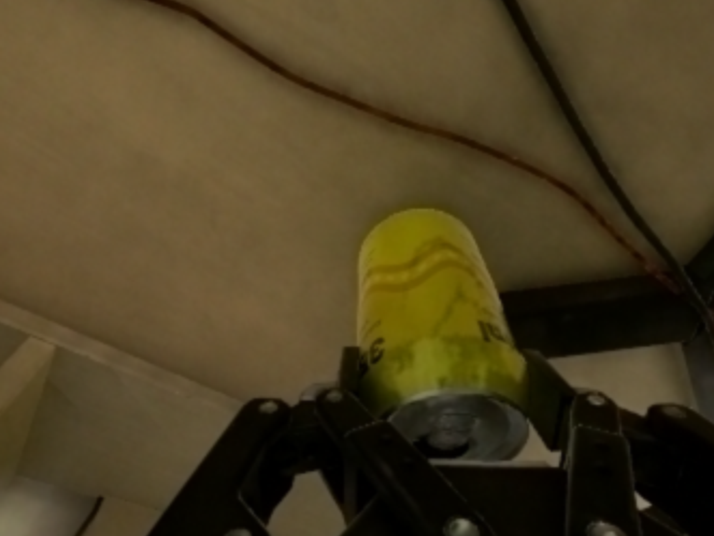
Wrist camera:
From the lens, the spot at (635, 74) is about 19.9 cm away.
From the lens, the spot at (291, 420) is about 10.9 cm away.
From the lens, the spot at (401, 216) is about 20.7 cm away.
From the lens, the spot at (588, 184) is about 22.7 cm away.
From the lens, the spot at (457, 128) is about 21.6 cm away.
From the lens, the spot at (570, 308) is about 24.1 cm away.
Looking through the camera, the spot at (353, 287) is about 27.2 cm away.
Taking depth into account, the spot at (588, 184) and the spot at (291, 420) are 20.7 cm apart.
